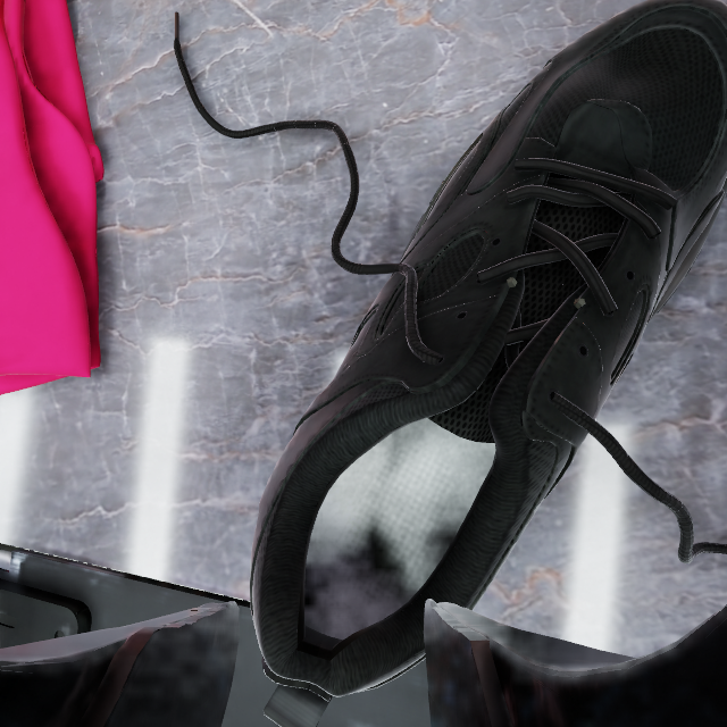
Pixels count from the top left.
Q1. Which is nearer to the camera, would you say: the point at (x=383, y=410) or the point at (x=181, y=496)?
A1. The point at (x=383, y=410).

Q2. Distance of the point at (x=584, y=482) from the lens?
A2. 9.3 inches.

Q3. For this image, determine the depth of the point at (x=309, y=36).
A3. 11.1 inches.

